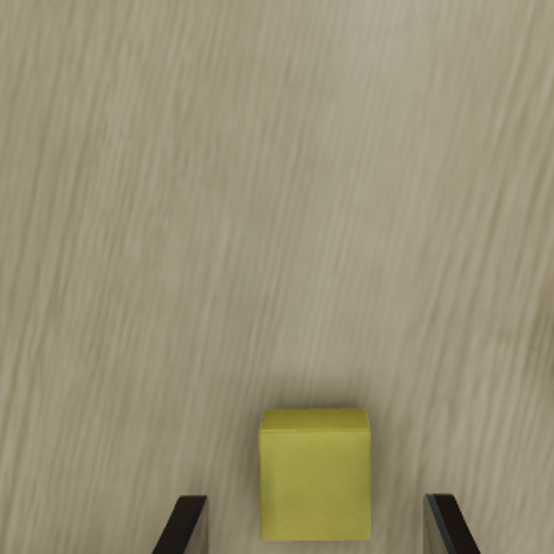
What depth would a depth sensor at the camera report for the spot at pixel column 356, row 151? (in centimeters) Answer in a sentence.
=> The camera sees the spot at pixel column 356, row 151 at a depth of 10.8 centimeters.
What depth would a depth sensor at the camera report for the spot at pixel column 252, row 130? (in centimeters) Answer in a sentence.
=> The camera sees the spot at pixel column 252, row 130 at a depth of 11.0 centimeters.
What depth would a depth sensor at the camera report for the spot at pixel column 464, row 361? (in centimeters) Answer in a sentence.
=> The camera sees the spot at pixel column 464, row 361 at a depth of 12.0 centimeters.
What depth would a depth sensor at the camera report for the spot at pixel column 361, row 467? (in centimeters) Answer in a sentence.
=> The camera sees the spot at pixel column 361, row 467 at a depth of 11.9 centimeters.
